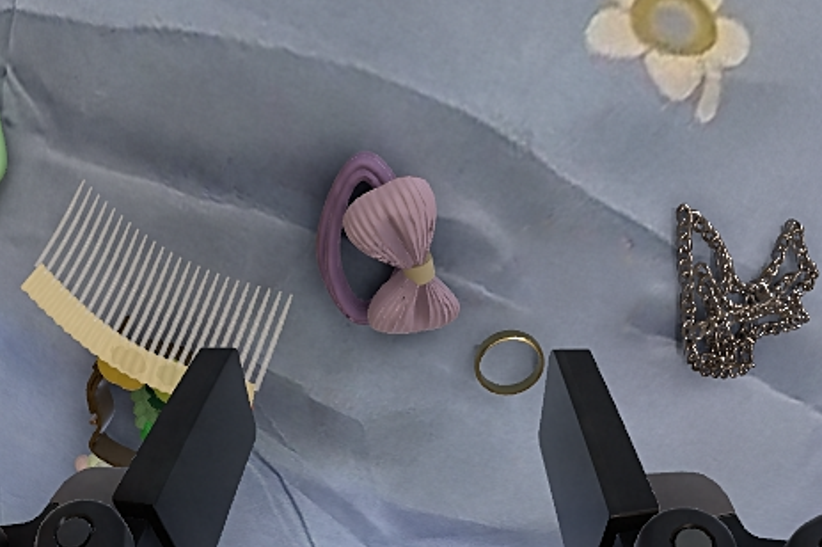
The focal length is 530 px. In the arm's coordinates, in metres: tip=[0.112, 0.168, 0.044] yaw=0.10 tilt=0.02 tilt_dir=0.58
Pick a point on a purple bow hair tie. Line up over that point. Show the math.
Purple bow hair tie: at (391, 237)
Spot straight below the gripper: (402, 266)
Offset right in the image ≈ -0.002 m
Offset up in the image ≈ 0.012 m
Image right, in the arm's axes = (cos(yaw), sin(yaw)) = (cos(0.10), sin(0.10)) = (0.995, 0.100)
Image up, in the arm's axes = (-sin(yaw), cos(yaw)) = (-0.100, 0.995)
Move = offset right · image right + offset up · image up = -0.002 · (0.995, 0.100) + 0.012 · (-0.100, 0.995) = (-0.003, 0.012) m
Goal = tip + move = (0.112, 0.168) + (-0.003, 0.012) = (0.109, 0.180) m
Length of the move = √((-0.003)² + 0.012²) = 0.012 m
Lined up to begin with (within 0.02 m)? 0.012 < 0.02, so yes
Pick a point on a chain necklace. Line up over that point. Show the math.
Chain necklace: at (787, 311)
Spot straight below the gripper: (402, 266)
Offset right in the image ≈ 0.138 m
Offset up in the image ≈ -0.021 m
Image right, in the arm's axes = (cos(yaw), sin(yaw)) = (cos(0.10), sin(0.10)) = (0.995, 0.100)
Image up, in the arm's axes = (-sin(yaw), cos(yaw)) = (-0.100, 0.995)
Move = offset right · image right + offset up · image up = 0.138 · (0.995, 0.100) + (-0.021) · (-0.100, 0.995) = (0.139, -0.007) m
Goal = tip + move = (0.112, 0.168) + (0.139, -0.007) = (0.251, 0.161) m
Length of the move = √(0.139² + (-0.007)²) = 0.139 m
Lined up to begin with (within 0.02 m)? 0.139 ≥ 0.02, so no
